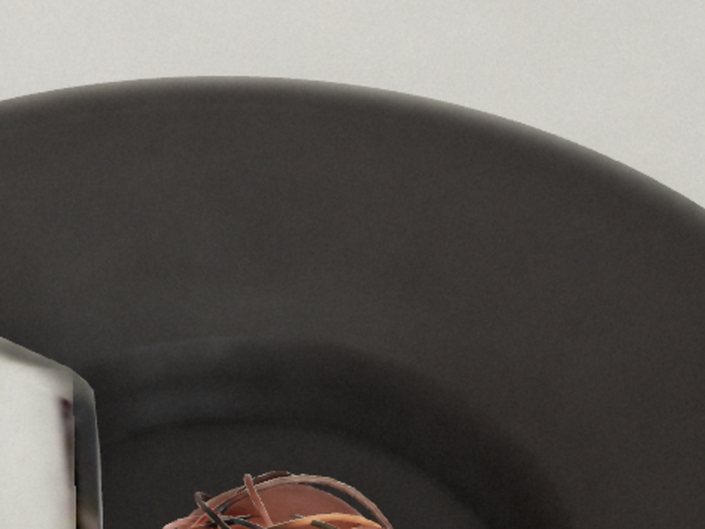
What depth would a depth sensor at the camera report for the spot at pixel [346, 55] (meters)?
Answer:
About 0.466 meters.
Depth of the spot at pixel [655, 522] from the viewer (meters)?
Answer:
0.292 meters or so.
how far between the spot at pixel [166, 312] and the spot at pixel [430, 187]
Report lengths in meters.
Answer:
Around 0.061 meters.
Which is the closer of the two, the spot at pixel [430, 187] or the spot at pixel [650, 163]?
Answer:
The spot at pixel [430, 187] is in front.
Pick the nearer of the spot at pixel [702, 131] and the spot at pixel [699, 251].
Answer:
Looks like the spot at pixel [699, 251].
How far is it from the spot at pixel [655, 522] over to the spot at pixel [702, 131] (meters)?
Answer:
Around 0.182 meters, point to point.
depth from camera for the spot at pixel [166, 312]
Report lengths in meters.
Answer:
Looks like 0.333 meters.
